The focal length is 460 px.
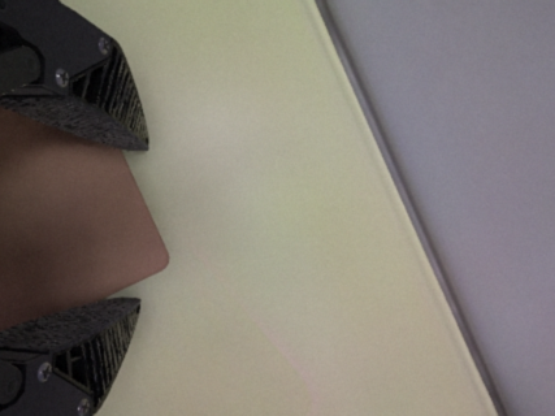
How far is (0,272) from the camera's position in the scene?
0.18 meters

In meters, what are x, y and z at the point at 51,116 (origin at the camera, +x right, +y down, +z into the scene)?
(-0.071, -0.029, 0.146)

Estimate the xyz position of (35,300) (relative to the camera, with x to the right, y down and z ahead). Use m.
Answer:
(-0.094, 0.036, 0.181)

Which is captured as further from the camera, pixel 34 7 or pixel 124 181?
pixel 124 181

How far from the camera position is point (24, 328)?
0.14 metres

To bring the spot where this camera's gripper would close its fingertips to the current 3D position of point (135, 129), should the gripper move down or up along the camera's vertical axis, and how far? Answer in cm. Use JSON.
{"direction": "up", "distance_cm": 3.6}

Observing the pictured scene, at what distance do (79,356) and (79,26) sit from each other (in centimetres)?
9.5

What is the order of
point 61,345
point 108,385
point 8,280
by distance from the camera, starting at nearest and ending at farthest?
1. point 61,345
2. point 108,385
3. point 8,280

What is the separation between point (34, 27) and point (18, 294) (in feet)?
0.36

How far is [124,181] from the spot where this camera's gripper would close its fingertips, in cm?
2.0

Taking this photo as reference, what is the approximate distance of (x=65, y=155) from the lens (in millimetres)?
185

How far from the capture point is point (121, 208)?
19.2 centimetres

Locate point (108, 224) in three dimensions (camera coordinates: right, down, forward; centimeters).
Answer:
(-6.9, 0.7, 19.0)

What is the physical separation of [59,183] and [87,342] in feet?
0.24

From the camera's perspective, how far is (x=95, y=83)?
142mm

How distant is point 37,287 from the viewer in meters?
0.18

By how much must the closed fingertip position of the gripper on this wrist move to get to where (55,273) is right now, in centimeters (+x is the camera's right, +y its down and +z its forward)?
(-2.9, 1.9, -1.6)

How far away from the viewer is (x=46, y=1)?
11.6cm

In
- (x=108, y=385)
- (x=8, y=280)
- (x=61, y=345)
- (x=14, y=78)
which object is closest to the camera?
(x=14, y=78)

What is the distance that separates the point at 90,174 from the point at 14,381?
0.10 metres

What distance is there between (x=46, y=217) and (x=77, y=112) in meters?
0.06

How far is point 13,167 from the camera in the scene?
179 millimetres

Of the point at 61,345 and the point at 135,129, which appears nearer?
the point at 61,345

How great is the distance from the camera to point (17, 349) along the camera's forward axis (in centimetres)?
12.4

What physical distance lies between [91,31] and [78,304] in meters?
0.11

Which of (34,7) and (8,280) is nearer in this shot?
(34,7)
